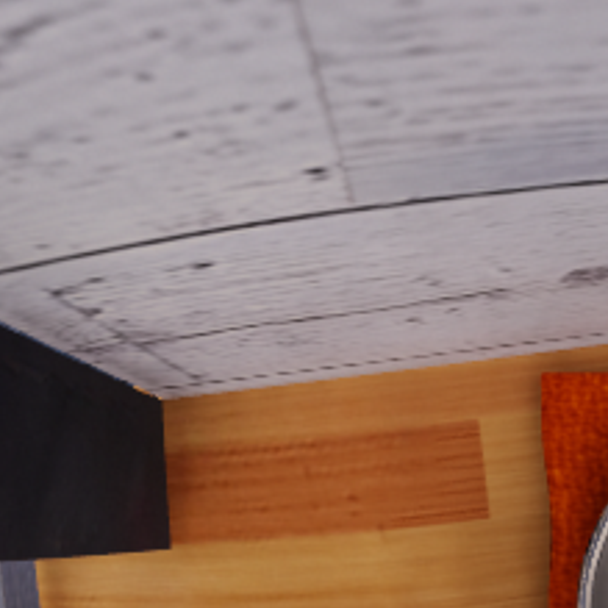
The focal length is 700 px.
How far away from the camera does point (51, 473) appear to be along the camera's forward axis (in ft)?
0.52

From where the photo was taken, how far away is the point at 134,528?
0.20 meters

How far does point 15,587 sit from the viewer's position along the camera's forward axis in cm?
21.4

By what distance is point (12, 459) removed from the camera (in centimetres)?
14.2

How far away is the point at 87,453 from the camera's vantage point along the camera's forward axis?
0.18m

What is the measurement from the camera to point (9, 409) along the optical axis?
145mm

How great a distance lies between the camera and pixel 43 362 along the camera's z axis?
0.16 metres

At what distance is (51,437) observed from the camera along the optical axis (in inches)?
6.33

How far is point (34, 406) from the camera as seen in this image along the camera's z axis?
15.6 centimetres
